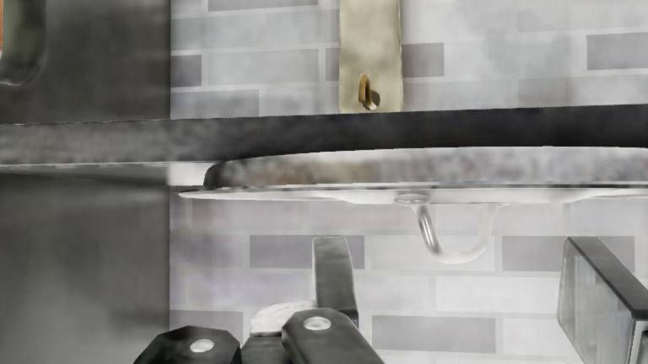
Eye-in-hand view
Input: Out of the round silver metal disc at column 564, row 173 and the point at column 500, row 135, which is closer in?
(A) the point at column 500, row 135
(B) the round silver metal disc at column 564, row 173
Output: B
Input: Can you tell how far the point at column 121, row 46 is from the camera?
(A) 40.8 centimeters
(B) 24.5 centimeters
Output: B
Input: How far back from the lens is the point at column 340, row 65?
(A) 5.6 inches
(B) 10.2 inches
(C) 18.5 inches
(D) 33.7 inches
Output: B
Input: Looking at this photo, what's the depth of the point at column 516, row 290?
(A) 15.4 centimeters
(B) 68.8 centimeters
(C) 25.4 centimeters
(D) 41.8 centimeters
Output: C
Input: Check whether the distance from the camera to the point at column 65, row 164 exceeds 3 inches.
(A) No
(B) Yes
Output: B
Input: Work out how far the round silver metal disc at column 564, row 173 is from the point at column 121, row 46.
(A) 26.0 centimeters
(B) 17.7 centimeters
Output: B
